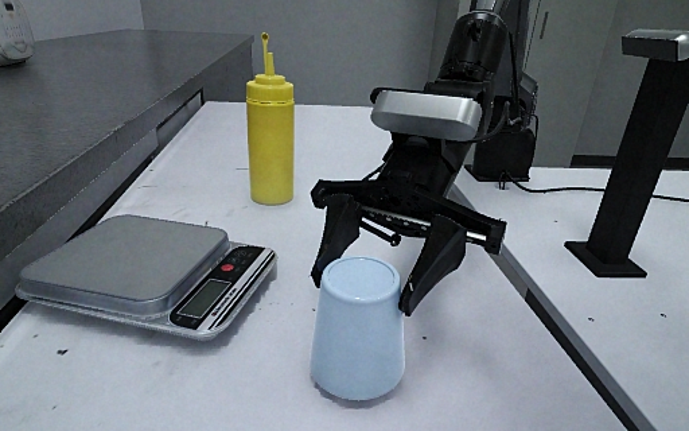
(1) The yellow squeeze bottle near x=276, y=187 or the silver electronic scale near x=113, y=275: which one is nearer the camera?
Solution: the silver electronic scale
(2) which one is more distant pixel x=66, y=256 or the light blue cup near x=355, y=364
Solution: pixel x=66, y=256
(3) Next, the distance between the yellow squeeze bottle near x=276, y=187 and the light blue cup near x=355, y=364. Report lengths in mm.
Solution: 352 millimeters
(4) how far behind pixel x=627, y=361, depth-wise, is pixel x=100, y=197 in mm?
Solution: 201 millimeters
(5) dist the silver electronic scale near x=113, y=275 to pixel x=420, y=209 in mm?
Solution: 271 millimeters
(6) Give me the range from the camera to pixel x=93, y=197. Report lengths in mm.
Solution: 552 millimeters
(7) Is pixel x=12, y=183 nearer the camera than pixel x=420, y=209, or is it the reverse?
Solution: pixel x=420, y=209
